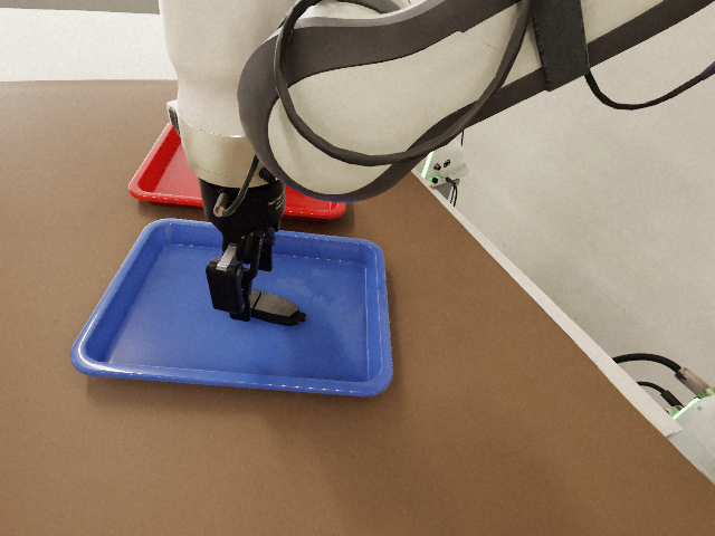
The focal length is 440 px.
Question: Please tell me the depth of the spot at column 273, row 48 as seen from the camera. Tell me briefly.
Answer: Its depth is about 20.9 centimetres.

Question: Please tell me the depth of the spot at column 459, row 262 as seen from the camera. Tell me briefly.
Answer: Its depth is about 68.8 centimetres.

Question: Please tell me the depth of the spot at column 435, row 505 as seen from the camera. Tell me briefly.
Answer: Its depth is about 40.9 centimetres.

Question: Please tell me the depth of the spot at column 380, row 254 as seen from the camera. Tell me briefly.
Answer: Its depth is about 62.9 centimetres.

Question: Please tell me the depth of the spot at column 697, row 433 as seen from the camera. Tell me briefly.
Answer: Its depth is about 56.9 centimetres.

